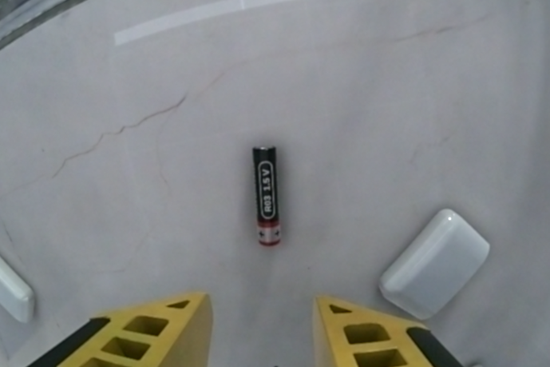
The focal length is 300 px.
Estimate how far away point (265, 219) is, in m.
0.125
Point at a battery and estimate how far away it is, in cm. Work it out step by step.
Location: (265, 158)
Endpoints: (264, 145), (268, 246)
Size in the image = sqrt((268 - 264)^2 + (246 - 145)^2) = 101 px
Real size ≈ 4.4 cm
Distance from the camera = focal length * real size / size in the image = 300 * 4.4 / 101 = 13.1 cm
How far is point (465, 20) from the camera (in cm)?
12.0
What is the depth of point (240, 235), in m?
0.137
